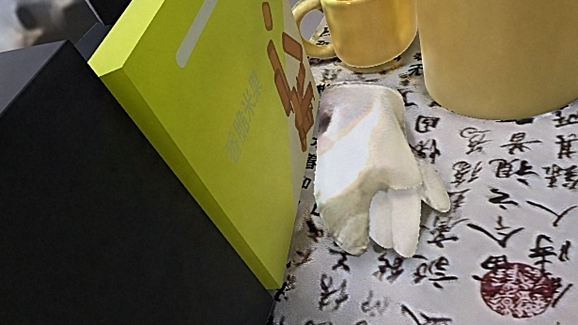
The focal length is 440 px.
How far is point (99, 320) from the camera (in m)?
0.179
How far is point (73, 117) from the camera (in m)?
0.162
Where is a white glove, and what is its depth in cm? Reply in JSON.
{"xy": [358, 145], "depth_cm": 33.9}
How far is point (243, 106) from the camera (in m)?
0.280
